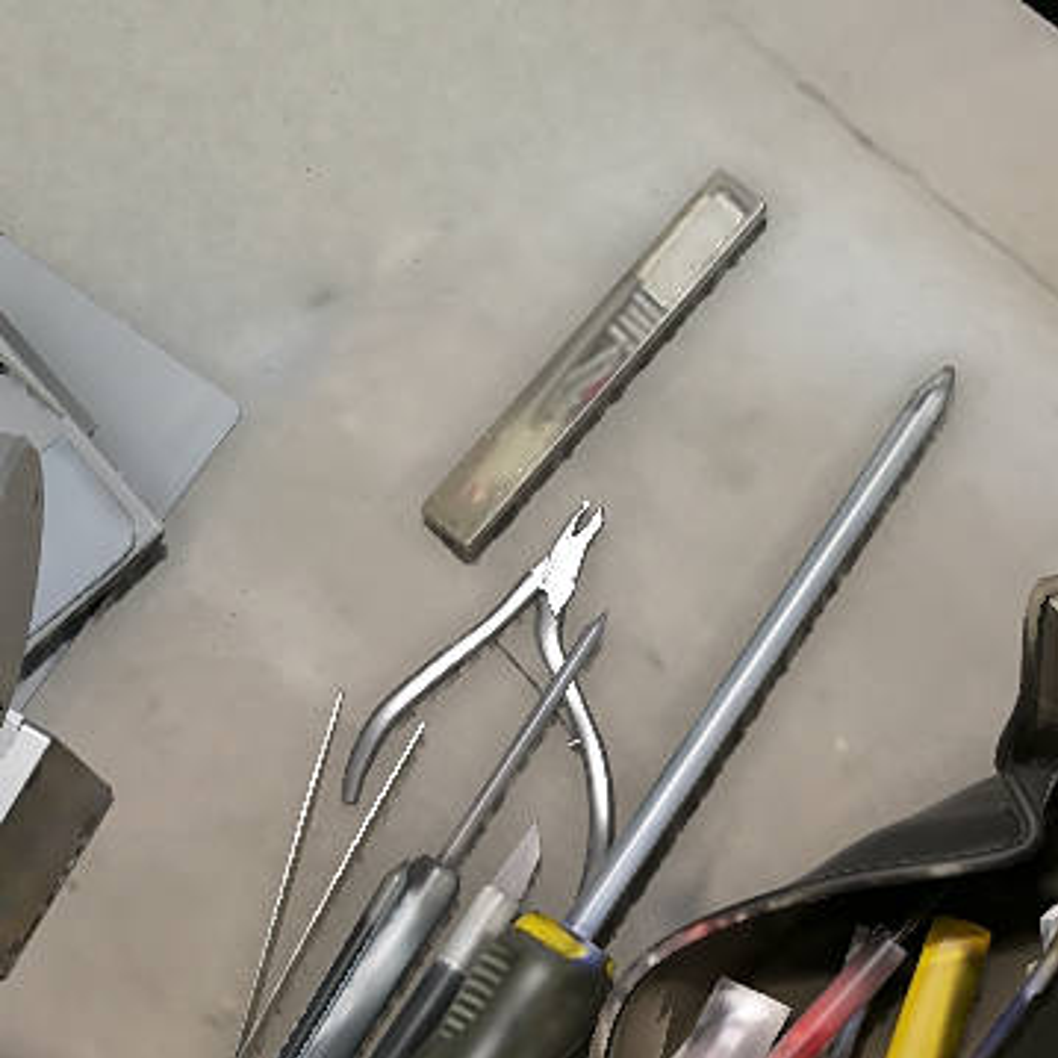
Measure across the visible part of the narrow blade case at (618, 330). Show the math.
Actual size: about 9.7 cm
Endpoints: (444, 530), (745, 185)
Size in pixels = sqrt((745 - 444)^2 + (530 - 185)^2) = 458 px
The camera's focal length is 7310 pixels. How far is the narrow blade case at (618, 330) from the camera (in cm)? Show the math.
Depth = focal length * actual size / size in pixels = 7310 * 9.7 / 458 = 154.8 cm
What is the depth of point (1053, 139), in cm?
156.7
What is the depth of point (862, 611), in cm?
155.3
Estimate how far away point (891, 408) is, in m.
1.56
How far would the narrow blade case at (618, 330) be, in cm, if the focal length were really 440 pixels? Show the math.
Depth = focal length * actual size / size in pixels = 440 * 9.7 / 458 = 9.3 cm
